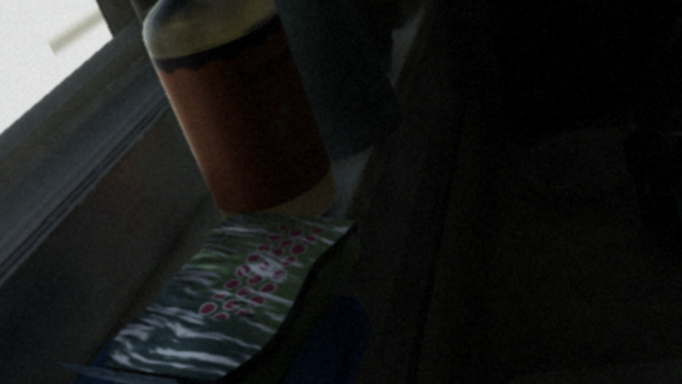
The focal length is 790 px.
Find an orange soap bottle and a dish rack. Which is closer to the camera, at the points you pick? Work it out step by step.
Orange soap bottle: pixel (223, 80), depth ≈ 36.5 cm
Dish rack: pixel (647, 135), depth ≈ 67.2 cm
Depths: 36.5 < 67.2
Closer: orange soap bottle
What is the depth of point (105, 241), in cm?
38.7
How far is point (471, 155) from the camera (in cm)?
93.8
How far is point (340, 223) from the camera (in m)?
0.363
